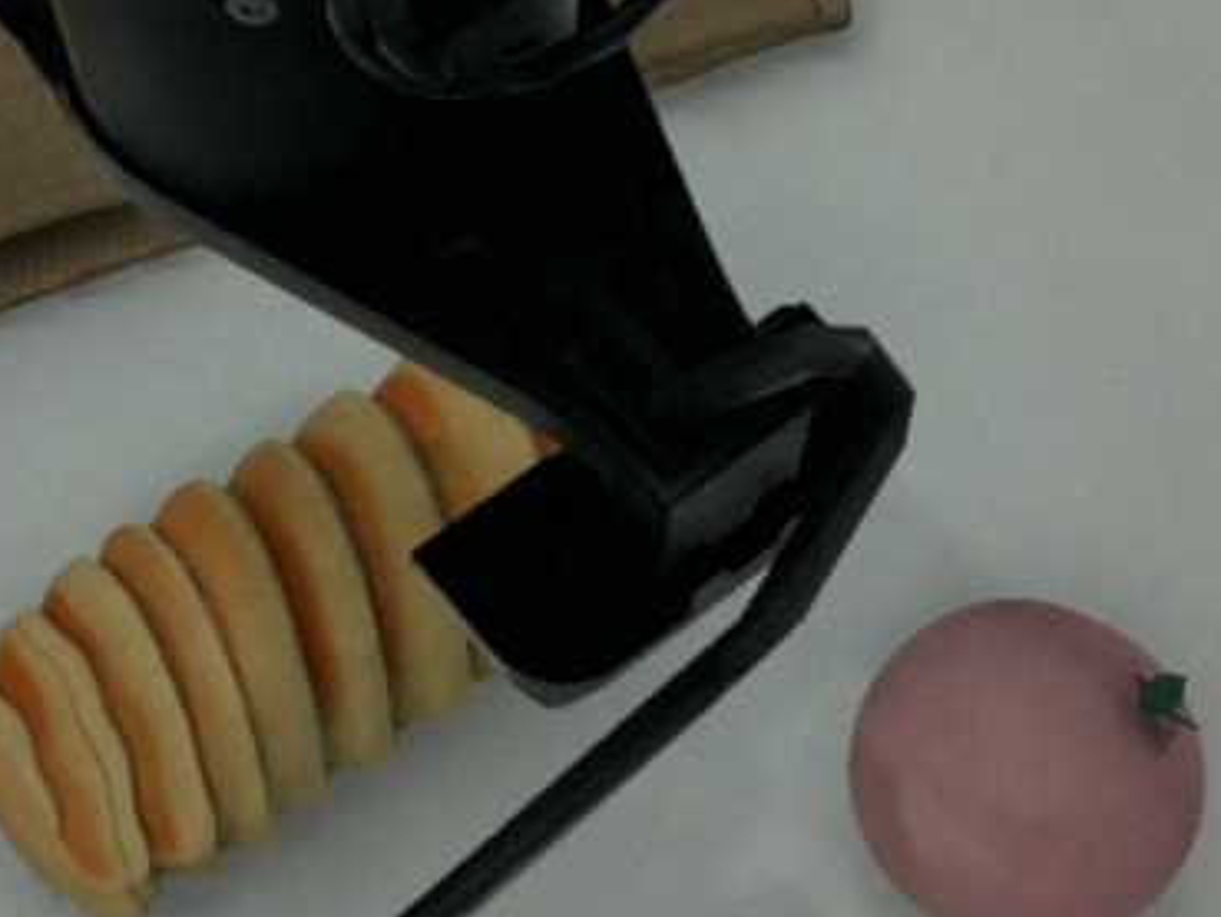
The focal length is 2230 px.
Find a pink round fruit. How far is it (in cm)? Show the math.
Pixel: (1057, 729)
Edge pixels: (865, 695), (1187, 856)
Size in pixels = √((1187 − 865)² + (856 − 695)²) = 360 px
Actual size ≈ 6.1 cm
Depth = focal length × actual size / size in pixels = 2230 × 6.1 / 360 = 37.8 cm
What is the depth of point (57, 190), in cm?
46.5
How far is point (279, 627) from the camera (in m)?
0.386
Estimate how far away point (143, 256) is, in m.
0.477
